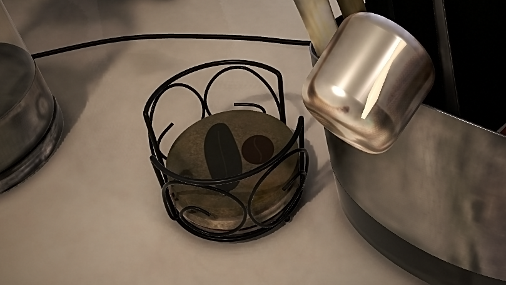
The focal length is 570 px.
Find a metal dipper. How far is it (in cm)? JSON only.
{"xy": [366, 99], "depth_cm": 22.4}
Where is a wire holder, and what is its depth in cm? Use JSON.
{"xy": [166, 196], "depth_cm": 41.2}
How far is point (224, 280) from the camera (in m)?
0.394
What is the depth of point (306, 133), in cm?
49.2
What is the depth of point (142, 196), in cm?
45.8
